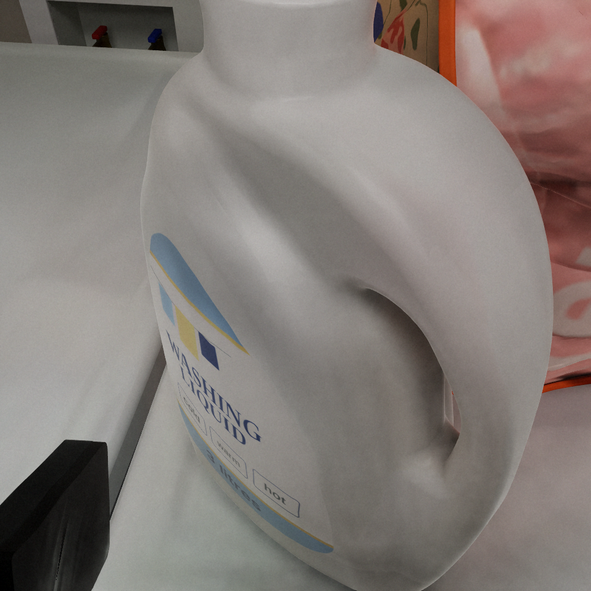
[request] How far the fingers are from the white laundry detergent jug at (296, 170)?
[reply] around 9cm
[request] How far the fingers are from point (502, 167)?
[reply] around 11cm
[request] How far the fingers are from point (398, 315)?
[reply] around 11cm
